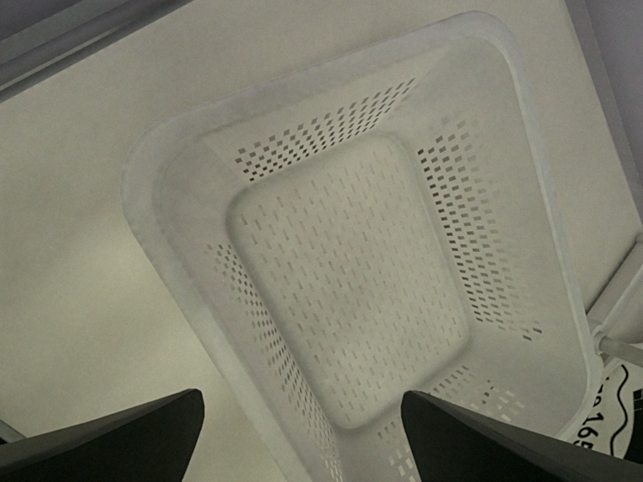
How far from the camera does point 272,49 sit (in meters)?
0.243

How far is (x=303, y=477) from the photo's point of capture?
165 millimetres

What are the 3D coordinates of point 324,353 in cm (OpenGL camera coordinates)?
(0.3, -11.3, -28.1)

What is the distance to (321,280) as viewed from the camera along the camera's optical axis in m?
0.274

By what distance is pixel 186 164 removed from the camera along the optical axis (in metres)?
0.146

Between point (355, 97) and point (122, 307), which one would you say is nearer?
point (355, 97)

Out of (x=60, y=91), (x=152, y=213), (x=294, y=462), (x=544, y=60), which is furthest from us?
(x=544, y=60)

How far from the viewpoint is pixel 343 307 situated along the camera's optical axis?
0.933ft

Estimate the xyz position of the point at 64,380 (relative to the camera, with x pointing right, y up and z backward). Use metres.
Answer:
(-0.195, -0.106, -0.213)

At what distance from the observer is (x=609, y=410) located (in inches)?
15.72

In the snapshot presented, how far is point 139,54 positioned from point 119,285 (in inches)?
6.99

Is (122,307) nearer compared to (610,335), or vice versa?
(122,307)

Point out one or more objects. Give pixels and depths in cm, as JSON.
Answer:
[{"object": "white plastic basket", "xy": [164, 174], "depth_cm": 13.2}]

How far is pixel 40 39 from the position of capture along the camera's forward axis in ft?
0.711

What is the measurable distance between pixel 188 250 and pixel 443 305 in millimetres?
286

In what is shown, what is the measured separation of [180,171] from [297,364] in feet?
0.660

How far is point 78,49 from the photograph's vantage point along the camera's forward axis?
0.735ft

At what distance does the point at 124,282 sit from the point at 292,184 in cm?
15.8
